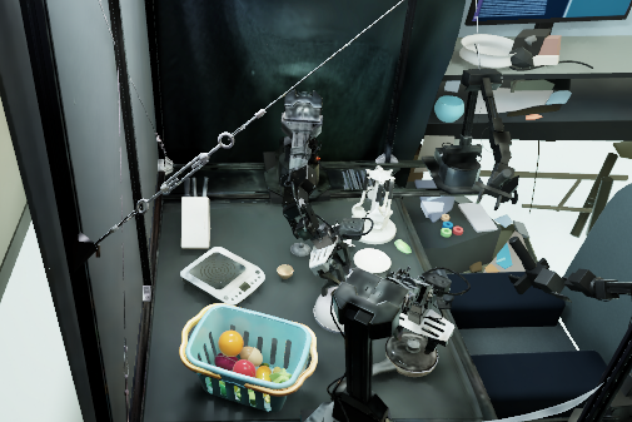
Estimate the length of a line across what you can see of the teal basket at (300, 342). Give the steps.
True size: about 27.7 cm
Opposite edges: (181, 338), (310, 374)
Size in pixels = sqrt((310 - 181)^2 + (374 - 338)^2) = 134 px
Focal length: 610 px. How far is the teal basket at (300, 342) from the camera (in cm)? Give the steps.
Distance = focal length * true size / size in pixels = 610 * 27.7 / 134 = 126.1 cm
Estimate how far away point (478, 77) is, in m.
1.727
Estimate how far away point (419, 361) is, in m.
1.342
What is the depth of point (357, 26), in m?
1.806
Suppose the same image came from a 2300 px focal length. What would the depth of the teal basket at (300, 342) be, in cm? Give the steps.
Distance = focal length * true size / size in pixels = 2300 * 27.7 / 134 = 475.4 cm
